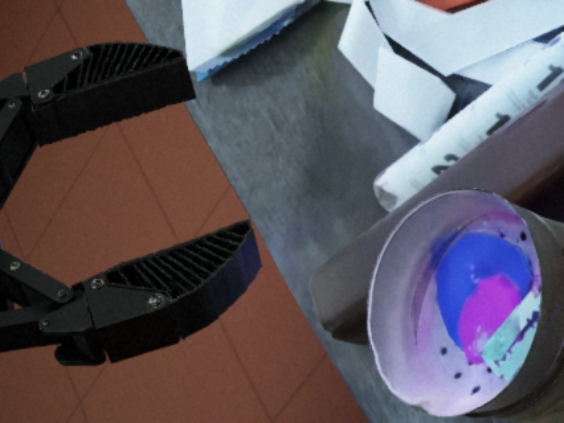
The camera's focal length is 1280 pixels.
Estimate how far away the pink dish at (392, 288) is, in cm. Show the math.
True span ≈ 10.3 cm
Edges: (465, 187), (465, 413)
Apparent span = 413 - 187 = 226 px
Depth = focal length · true span / apparent span = 1280 · 10.3 / 226 = 58.3 cm
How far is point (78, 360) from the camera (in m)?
0.499
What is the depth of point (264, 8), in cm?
85.1
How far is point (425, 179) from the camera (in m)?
0.700
